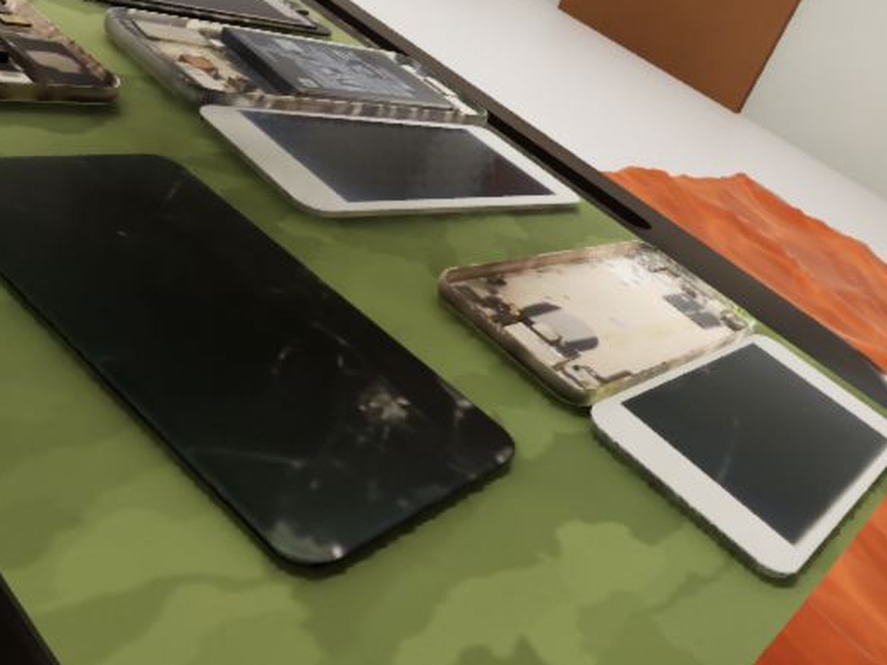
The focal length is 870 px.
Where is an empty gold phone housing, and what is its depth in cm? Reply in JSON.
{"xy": [669, 316], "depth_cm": 33.4}
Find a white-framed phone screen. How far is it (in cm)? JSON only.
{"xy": [757, 487], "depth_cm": 24.8}
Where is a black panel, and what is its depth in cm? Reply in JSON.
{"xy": [96, 261], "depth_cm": 20.6}
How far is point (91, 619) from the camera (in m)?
0.135
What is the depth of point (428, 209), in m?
0.321
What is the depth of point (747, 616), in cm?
20.5
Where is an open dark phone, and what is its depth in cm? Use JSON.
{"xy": [287, 60], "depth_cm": 37.2}
